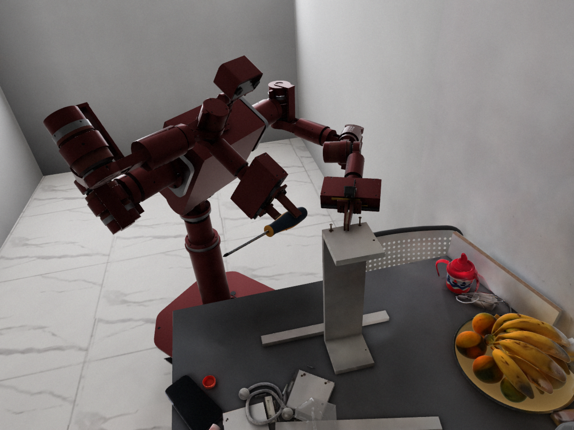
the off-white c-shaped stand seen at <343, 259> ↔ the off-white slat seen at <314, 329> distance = 16.4 inches
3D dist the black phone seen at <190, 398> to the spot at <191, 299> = 40.3 inches
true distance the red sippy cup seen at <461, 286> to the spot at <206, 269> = 38.0 inches
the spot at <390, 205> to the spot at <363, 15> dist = 38.6 inches
